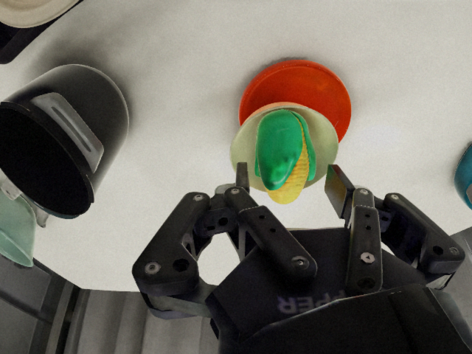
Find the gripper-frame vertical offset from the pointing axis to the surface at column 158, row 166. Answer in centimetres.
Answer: 2.6 centimetres down
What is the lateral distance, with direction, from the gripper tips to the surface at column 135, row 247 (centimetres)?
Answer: 21.1 centimetres left
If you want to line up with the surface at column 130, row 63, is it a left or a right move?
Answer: Left
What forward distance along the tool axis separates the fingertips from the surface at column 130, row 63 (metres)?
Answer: 0.034 metres
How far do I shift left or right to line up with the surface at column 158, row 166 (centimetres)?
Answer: 11.9 centimetres left
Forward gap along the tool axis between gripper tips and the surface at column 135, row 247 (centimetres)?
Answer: 12.2 centimetres
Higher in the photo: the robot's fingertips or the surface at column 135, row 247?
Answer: The robot's fingertips
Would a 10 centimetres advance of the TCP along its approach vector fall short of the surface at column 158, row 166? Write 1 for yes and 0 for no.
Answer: 0
